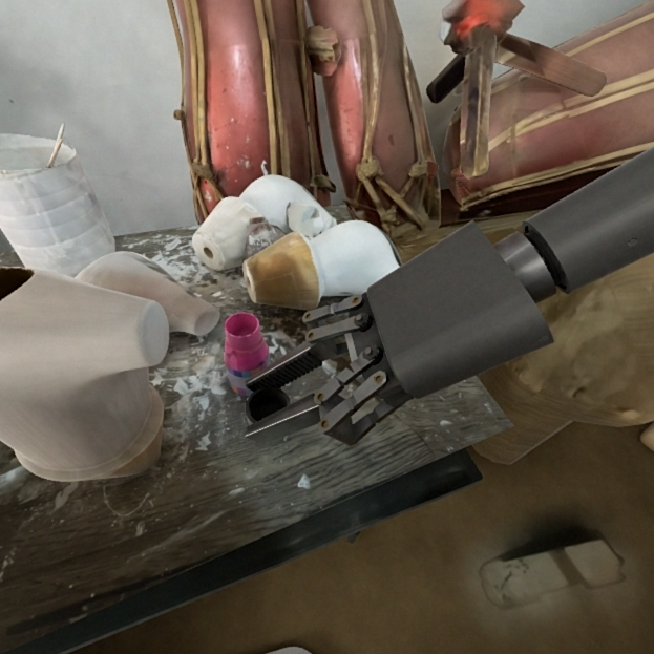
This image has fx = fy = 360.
Camera-to-white molded form at [51, 339] range, in mm? Don't use digits. Answer: One hundred fifty-five millimetres
How far into the scene is the long red cylinder at [367, 82], counting from the camera, in mm? Don't use digits. Answer: Five hundred eighty-nine millimetres
Give me the range from the camera to the spot at pixel [88, 22]. Use mm. Don't use digits. Answer: Five hundred sixty-four millimetres
How far off is the spot at pixel [502, 415] from the long red cylinder at [367, 82], in mm? Don't use digits. Answer: Five hundred forty-six millimetres
